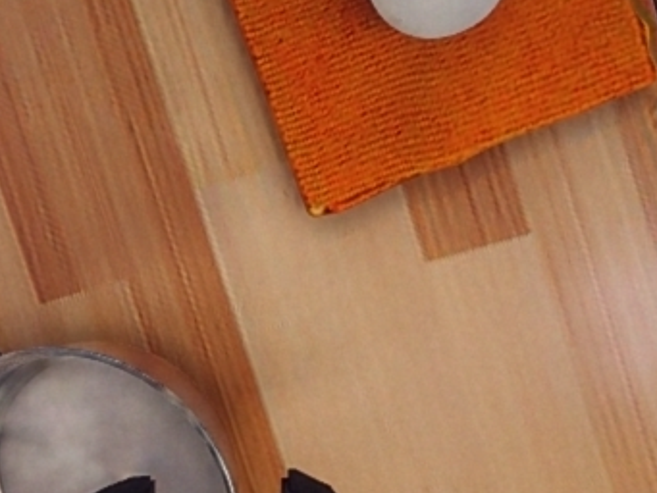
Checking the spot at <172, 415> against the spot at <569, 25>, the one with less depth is the spot at <569, 25>.
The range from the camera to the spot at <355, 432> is 0.254 meters.
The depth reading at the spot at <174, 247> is 0.249 meters.
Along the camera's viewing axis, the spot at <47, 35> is 0.242 meters out.
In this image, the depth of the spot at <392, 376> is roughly 0.250 meters.
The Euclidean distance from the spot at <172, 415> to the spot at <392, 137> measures 0.107 meters.
